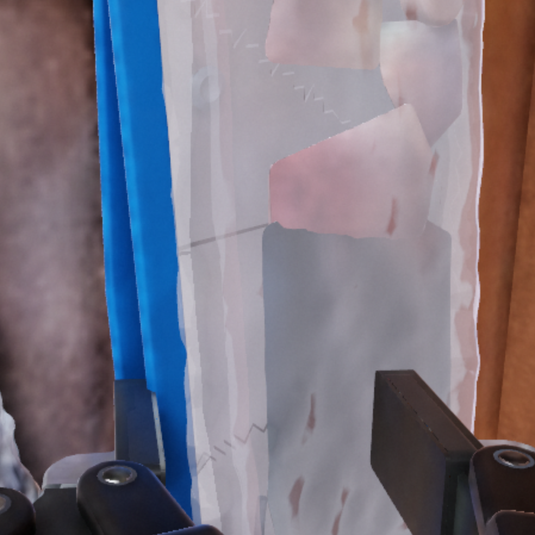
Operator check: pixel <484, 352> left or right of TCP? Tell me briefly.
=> Right, judging by the image.
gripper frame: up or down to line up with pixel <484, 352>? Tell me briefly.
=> Move the gripper down.
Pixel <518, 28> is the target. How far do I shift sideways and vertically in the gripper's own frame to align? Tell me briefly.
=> Move 3.5 inches to the right and 3.1 inches up.
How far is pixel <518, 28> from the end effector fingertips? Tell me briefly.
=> Distance is 5.7 inches.
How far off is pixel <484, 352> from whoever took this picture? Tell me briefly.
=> 10.3 inches from the camera.
